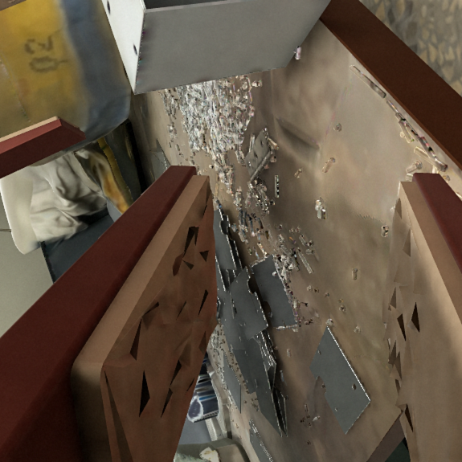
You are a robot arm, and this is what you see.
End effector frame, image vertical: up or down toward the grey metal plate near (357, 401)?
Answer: down
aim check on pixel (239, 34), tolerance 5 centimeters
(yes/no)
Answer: Yes.
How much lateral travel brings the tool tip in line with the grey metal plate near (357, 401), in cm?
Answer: right: 3.4
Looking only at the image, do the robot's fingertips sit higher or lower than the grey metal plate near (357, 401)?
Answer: Higher.
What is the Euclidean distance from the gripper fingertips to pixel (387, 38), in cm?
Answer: 21.3
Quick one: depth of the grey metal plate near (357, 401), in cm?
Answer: 35.7
